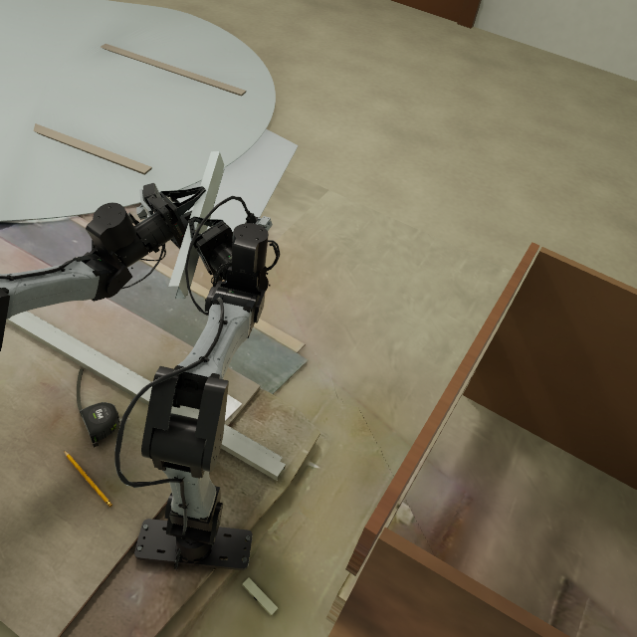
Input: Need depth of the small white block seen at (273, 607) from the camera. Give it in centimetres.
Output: 101.8
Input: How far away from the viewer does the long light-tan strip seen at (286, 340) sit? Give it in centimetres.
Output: 143.9
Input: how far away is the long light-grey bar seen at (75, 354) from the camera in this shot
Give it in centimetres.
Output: 125.8
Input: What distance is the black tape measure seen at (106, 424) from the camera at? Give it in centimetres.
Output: 113.3
